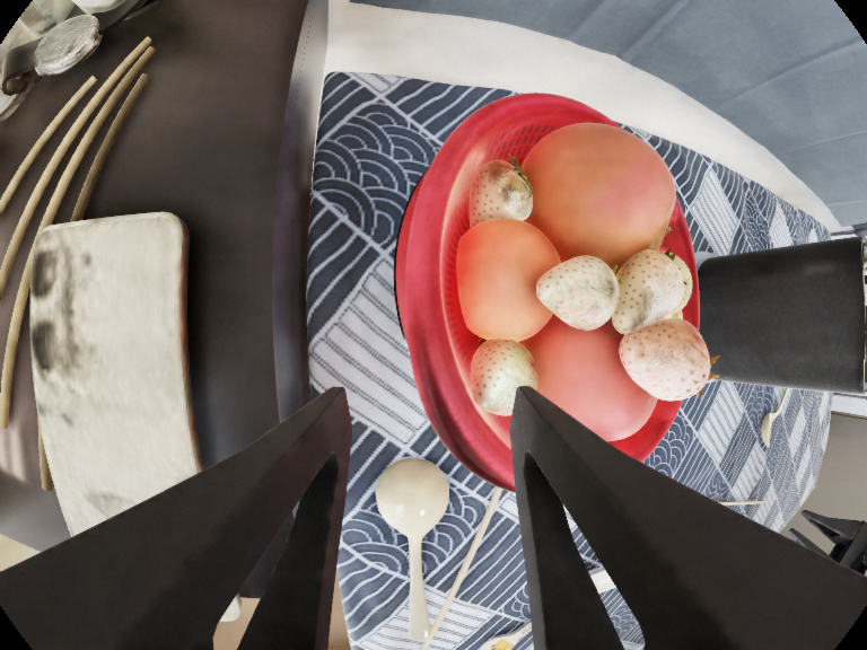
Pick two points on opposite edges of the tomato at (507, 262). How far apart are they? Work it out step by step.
Real size: about 4.6 cm
Opposite edges: (502, 339), (511, 219)
Apparent size = sqrt((511 - 502)^2 + (339 - 219)^2) = 120 px
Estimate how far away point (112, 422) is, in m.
0.086
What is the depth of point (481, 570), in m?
0.206
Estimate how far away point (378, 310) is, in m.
0.186
